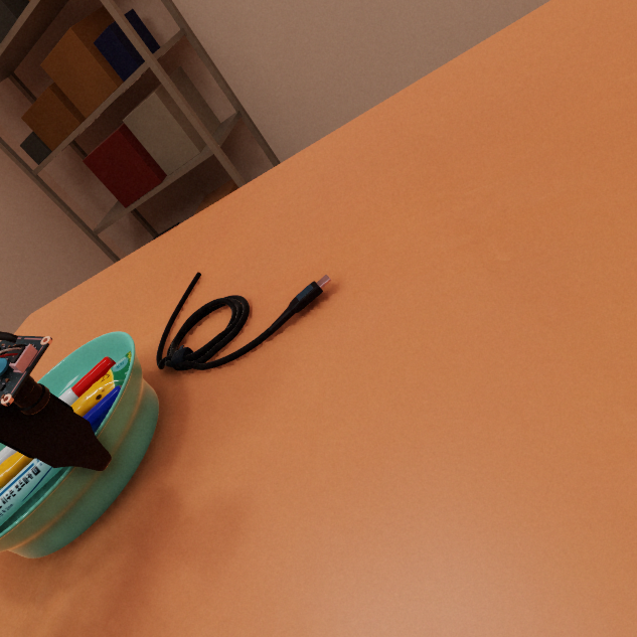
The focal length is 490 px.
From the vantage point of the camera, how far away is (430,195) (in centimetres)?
33.9

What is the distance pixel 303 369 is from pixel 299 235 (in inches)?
6.58

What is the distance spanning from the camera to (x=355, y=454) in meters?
0.211

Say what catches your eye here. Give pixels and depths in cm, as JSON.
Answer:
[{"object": "coiled black cable", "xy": [239, 305], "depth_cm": 37.1}]

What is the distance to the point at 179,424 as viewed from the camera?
0.306 metres

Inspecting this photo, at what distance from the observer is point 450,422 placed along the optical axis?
199mm

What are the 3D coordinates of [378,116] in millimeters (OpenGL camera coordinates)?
(54, 193, -507)

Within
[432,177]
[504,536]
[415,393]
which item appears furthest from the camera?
[432,177]

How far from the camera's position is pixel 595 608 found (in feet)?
0.433

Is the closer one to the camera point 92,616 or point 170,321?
point 92,616

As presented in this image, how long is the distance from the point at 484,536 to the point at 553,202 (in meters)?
0.175

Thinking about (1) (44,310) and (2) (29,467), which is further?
(1) (44,310)

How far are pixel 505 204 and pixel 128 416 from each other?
0.816ft

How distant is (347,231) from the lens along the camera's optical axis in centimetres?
36.8

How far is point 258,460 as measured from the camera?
0.791 ft

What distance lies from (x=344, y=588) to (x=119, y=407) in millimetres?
175

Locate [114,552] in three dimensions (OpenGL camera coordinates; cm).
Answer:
(-11.4, -13.1, -24.7)

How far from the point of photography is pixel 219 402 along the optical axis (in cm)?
29.9
